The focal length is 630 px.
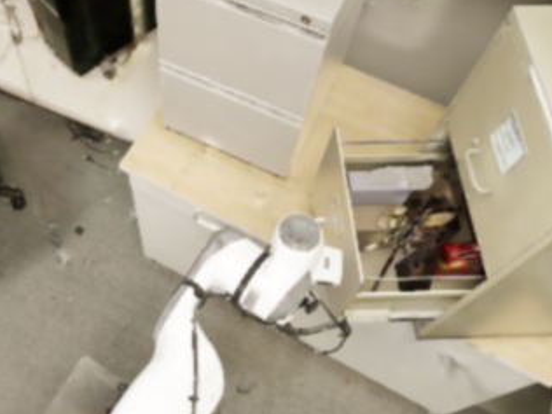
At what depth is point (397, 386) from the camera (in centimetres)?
231.3

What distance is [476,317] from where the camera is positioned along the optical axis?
146.4cm

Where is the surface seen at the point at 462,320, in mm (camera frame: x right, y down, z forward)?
(398, 242, 1486)

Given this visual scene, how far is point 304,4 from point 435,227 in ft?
2.006

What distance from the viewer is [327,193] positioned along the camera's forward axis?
4.803 ft

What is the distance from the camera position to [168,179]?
1735 mm

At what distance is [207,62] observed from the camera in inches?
55.65

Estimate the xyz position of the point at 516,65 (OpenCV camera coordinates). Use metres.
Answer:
(0.396, -0.243, 1.104)

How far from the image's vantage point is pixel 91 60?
2.026 meters

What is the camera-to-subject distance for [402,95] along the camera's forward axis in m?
1.947

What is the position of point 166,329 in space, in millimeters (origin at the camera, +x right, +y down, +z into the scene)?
(-163, 175, 920)

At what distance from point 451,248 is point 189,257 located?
1053 mm

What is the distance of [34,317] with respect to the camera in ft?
7.880

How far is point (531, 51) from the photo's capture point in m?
1.060
